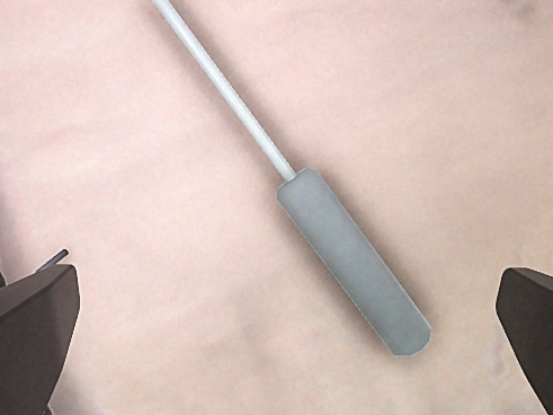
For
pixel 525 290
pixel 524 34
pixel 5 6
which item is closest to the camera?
pixel 525 290

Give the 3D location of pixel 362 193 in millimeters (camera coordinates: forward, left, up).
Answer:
(190, -30, 5)

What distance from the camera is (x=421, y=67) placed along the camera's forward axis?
0.19 meters

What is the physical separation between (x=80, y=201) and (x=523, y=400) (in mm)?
181

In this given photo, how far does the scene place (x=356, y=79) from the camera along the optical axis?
186 mm

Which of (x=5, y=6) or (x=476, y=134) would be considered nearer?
(x=5, y=6)

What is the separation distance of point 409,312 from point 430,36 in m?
0.10

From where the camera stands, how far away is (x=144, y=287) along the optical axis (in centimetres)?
18.3

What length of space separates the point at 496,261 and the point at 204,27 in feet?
0.44

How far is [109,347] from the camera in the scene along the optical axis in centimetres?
18.3

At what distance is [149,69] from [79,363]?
0.11 meters

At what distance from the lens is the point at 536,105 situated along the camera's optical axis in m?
0.20

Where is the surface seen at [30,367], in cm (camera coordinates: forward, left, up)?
(8.3, 4.1, -2.6)

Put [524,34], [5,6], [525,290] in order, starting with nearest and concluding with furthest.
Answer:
[525,290], [5,6], [524,34]

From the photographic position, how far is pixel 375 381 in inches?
7.76

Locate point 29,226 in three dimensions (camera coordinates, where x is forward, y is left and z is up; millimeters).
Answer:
(176, 86, -6)

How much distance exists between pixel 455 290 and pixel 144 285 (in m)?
0.11

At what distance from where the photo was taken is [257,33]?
181mm

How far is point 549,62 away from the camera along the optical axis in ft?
0.64

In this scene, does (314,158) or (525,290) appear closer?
(525,290)

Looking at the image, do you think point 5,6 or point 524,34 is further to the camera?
point 524,34

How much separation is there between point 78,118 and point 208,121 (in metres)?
0.04

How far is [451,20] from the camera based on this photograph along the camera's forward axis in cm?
18.9
